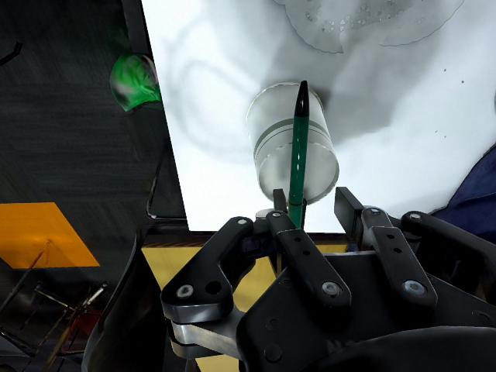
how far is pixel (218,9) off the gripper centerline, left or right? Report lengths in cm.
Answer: 7 left
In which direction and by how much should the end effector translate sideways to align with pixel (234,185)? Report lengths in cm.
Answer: 7 left
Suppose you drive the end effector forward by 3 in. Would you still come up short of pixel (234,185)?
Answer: Yes.
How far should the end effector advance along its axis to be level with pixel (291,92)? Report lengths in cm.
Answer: 8
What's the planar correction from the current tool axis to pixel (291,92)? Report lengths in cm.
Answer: 1 left, 7 up
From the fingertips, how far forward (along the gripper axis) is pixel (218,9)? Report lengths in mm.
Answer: 89
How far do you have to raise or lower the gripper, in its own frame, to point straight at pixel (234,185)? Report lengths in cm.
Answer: 4 down
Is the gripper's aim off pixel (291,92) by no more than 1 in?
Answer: No.
